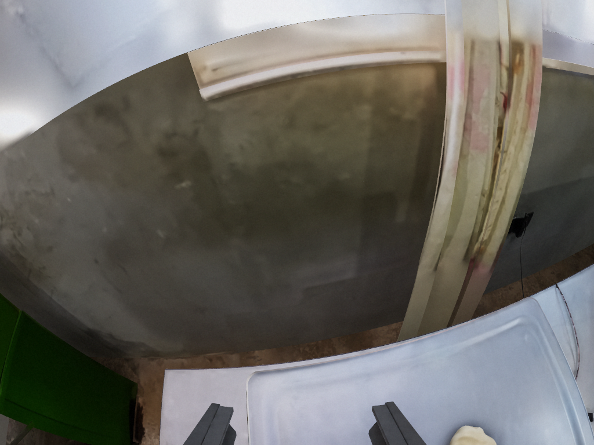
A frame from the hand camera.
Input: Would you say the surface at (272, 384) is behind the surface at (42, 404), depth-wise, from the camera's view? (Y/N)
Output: N
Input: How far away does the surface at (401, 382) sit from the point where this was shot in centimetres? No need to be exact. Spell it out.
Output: Twenty-two centimetres
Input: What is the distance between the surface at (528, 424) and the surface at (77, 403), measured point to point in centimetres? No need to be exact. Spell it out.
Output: One hundred twenty-nine centimetres
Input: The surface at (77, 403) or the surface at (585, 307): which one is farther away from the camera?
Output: The surface at (77, 403)
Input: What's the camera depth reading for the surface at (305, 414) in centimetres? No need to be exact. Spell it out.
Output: Twenty-one centimetres
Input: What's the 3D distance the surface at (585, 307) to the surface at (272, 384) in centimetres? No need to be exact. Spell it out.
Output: Fifty-one centimetres
